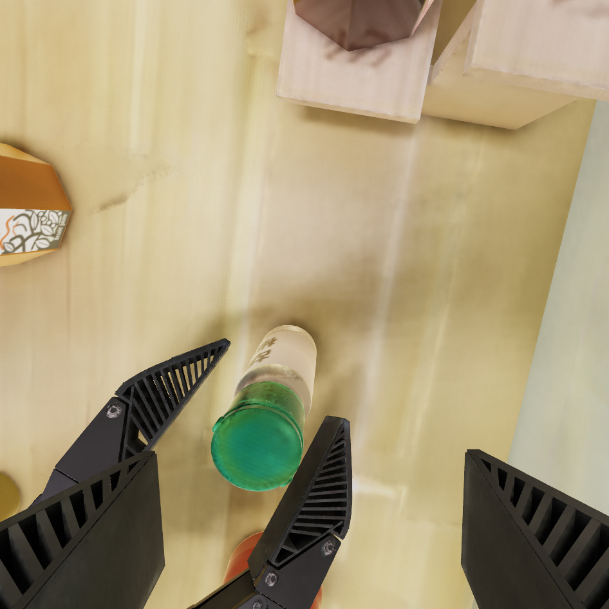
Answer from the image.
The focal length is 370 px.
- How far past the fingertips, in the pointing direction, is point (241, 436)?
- 4.9 cm
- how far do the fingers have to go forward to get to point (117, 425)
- 5.8 cm
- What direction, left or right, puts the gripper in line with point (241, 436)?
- left
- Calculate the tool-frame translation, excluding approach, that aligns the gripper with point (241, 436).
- 2.9 cm left and 1.6 cm down
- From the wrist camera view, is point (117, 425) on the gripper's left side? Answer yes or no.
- yes
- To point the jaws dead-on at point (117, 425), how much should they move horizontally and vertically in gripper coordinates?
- 7.9 cm left and 1.7 cm down
